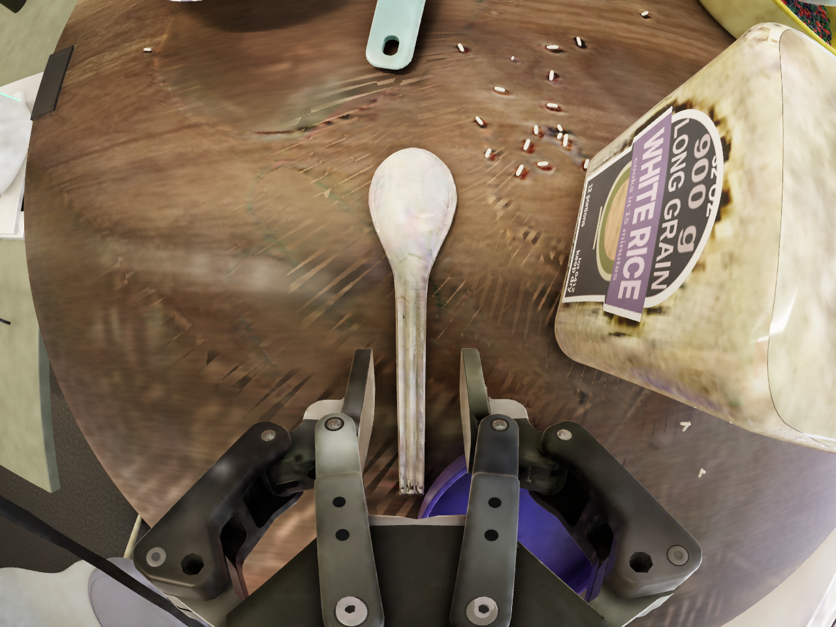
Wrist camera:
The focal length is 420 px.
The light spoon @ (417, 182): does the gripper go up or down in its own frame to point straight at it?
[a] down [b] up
b
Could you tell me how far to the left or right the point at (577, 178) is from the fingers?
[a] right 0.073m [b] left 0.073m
a
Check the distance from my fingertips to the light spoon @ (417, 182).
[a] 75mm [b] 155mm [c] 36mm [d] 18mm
a
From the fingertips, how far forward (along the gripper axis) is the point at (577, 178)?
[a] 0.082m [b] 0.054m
b
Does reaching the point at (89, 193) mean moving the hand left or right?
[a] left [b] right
a
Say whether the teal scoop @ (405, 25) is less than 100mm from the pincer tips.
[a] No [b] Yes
a
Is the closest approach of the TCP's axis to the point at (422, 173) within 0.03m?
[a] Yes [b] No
b
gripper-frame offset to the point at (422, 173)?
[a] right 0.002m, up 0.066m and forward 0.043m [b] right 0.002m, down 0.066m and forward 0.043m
a
